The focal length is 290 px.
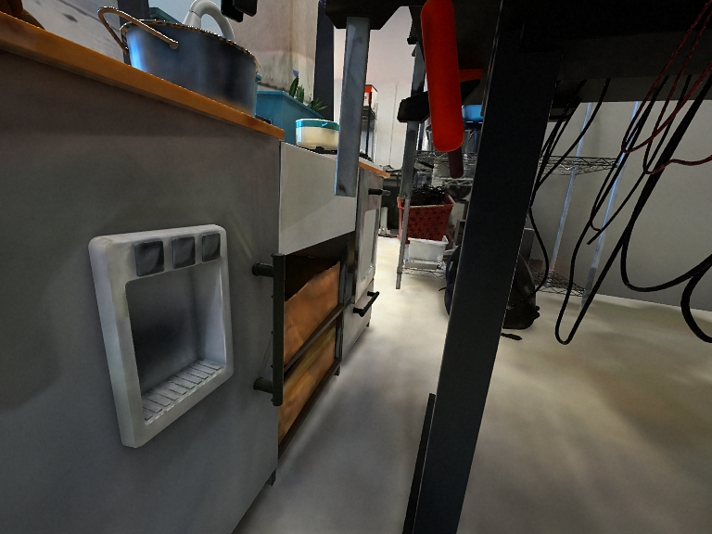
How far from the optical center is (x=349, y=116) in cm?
22.6

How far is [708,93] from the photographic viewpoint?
430 mm

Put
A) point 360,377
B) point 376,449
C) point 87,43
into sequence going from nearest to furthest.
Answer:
point 87,43
point 376,449
point 360,377

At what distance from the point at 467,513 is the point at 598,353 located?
0.892 m

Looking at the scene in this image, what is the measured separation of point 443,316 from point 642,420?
26.11 inches

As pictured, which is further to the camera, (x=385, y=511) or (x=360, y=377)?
(x=360, y=377)

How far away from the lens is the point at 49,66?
158 millimetres

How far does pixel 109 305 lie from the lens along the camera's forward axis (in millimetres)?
196

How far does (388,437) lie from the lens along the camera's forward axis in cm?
62.6

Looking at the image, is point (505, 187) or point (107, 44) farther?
point (107, 44)

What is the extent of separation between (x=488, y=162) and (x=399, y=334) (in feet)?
2.887

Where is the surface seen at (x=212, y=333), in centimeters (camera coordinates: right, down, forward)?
(-14.8, 6.9, 30.3)

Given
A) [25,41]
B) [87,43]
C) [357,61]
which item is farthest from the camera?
[87,43]

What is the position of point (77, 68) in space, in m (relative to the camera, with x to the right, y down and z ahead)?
(-0.155, -0.111, 0.163)

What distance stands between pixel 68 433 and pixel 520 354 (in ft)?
3.691

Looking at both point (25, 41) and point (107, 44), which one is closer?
point (25, 41)

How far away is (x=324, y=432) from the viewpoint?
627mm

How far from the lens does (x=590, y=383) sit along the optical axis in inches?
34.23

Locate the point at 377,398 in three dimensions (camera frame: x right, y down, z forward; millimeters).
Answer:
(55, 332, 743)

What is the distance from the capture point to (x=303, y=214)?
0.453m

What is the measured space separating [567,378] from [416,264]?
83.5 cm

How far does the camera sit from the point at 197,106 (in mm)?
240

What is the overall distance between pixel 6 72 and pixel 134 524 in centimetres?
33.2
